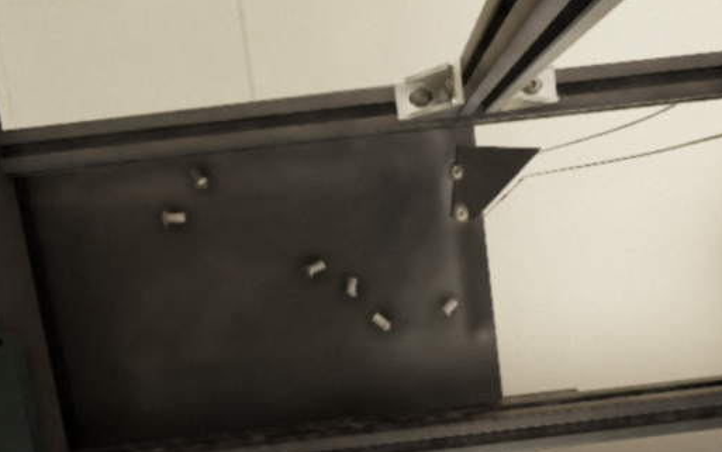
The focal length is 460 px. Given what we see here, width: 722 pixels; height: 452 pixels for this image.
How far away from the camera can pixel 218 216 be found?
0.819 ft

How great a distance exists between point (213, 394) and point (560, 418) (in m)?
0.185

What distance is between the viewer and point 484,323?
0.792ft

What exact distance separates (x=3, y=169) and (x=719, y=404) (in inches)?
14.62

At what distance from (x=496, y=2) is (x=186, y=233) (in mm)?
192

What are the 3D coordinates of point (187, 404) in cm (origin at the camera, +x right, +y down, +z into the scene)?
(-9.4, 9.9, 25.6)

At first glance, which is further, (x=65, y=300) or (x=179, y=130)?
(x=65, y=300)

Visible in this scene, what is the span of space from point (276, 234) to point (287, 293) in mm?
32

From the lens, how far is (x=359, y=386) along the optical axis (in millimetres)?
249

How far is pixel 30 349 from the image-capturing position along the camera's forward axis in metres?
0.235

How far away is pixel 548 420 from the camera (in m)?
0.221

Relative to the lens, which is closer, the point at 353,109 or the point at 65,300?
the point at 353,109

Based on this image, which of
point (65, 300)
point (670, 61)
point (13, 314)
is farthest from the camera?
point (65, 300)

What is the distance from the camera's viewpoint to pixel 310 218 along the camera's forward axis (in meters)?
0.246

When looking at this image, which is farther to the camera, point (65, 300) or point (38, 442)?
point (65, 300)

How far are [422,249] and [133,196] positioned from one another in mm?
155

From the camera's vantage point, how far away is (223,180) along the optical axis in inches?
9.78

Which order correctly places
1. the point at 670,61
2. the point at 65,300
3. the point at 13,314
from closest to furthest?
1. the point at 670,61
2. the point at 13,314
3. the point at 65,300

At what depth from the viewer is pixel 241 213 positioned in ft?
0.816

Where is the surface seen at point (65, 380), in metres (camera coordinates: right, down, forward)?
(-0.160, 0.085, 0.261)

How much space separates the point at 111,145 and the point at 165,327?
0.097 m

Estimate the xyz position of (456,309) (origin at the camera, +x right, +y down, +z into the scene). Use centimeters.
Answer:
(5.2, 4.5, 24.2)

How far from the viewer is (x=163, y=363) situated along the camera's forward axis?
0.841 feet
